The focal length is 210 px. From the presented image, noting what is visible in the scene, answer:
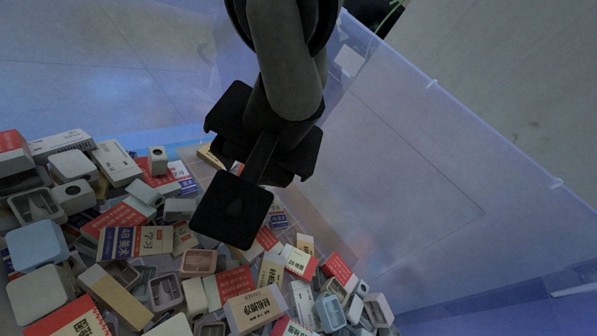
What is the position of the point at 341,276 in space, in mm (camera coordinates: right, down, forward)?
(53, 131, 260)

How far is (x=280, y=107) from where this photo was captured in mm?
139

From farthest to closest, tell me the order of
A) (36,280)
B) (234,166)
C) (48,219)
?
1. (234,166)
2. (48,219)
3. (36,280)

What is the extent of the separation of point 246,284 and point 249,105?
16.0 centimetres

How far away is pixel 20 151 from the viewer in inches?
5.94

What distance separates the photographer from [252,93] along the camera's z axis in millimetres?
165

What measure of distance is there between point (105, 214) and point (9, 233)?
0.049 m

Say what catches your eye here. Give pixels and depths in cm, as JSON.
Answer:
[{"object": "blue sharpener", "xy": [49, 249], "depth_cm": 13.6}, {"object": "gray sharpener", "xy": [54, 286], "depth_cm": 12.9}, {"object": "beige eraser", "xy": [91, 280], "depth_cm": 13.4}]

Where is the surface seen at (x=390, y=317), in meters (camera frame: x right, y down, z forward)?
(0.099, 0.159, 0.229)

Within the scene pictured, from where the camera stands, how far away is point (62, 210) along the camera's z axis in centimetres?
15.7

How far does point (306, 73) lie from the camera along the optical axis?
0.396 ft

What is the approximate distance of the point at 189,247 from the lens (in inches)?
8.00

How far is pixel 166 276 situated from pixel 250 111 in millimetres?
153

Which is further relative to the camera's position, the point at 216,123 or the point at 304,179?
the point at 304,179

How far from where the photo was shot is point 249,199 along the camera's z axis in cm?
14.0

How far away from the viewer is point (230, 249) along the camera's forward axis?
0.726 ft

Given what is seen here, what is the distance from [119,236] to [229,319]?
0.346ft

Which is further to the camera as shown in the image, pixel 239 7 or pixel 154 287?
pixel 154 287
